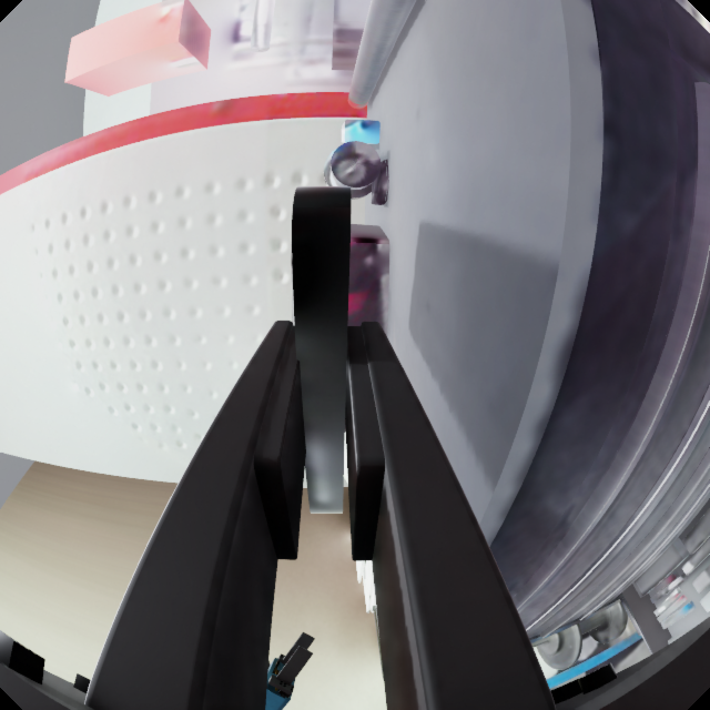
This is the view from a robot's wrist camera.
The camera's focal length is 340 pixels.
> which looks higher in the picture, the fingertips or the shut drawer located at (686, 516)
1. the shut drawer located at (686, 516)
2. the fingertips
2
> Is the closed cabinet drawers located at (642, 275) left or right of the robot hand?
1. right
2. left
1
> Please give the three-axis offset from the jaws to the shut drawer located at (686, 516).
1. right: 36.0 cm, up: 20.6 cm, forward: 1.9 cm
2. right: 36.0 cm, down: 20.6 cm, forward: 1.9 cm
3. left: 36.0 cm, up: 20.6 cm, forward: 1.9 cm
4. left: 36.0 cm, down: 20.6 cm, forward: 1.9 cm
2
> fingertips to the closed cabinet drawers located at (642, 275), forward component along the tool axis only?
0.8 cm.
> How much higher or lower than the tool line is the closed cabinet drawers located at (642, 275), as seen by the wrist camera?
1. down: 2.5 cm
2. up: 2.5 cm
2
